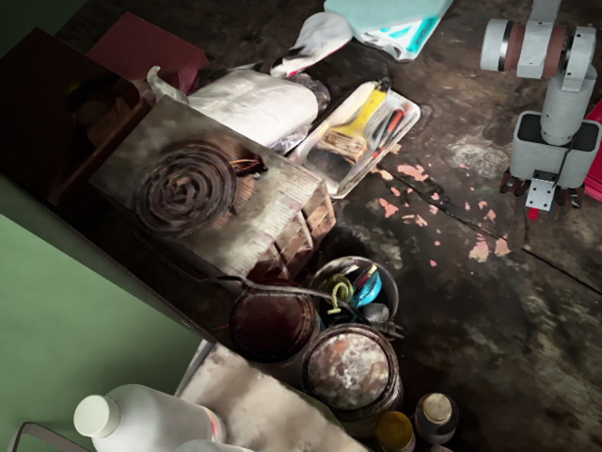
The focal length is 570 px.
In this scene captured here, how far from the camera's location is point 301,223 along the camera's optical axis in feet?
2.603

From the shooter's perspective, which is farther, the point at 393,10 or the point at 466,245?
the point at 393,10

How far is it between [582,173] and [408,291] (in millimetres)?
286

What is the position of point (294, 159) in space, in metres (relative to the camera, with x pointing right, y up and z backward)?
(-0.010, 0.109, -0.945)

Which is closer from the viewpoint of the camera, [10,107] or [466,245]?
[466,245]

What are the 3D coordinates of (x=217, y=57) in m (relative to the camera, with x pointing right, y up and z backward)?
(-0.161, 0.326, -1.112)

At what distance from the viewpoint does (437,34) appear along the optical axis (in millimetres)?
1007

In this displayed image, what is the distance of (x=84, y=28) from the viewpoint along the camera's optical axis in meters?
1.246

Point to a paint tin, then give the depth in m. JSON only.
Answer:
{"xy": [395, 404], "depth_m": 0.689}

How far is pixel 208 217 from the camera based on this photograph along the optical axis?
2.511 ft

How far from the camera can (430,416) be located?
0.637 metres

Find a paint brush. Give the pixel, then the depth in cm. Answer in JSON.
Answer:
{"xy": [339, 143], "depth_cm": 93.2}

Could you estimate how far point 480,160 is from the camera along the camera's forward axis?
0.886 metres

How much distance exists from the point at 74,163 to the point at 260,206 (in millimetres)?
345

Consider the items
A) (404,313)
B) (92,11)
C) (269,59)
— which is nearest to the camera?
(404,313)

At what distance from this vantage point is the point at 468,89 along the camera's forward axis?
944 millimetres

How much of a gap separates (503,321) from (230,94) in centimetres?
56.5

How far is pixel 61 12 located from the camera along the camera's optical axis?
211.4cm

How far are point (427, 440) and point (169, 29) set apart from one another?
3.020 feet
